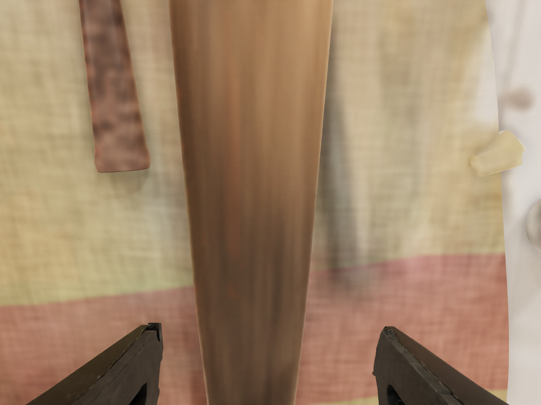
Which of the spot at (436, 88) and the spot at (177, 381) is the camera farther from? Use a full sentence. Given the spot at (436, 88) and the spot at (177, 381), the farther one from the lens is the spot at (177, 381).
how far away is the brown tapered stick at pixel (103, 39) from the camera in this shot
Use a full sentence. Measured from the camera, the brown tapered stick at pixel (103, 39) is 0.106 meters away.
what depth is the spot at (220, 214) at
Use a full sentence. In camera coordinates, the spot at (220, 214) has a depth of 0.106 meters.
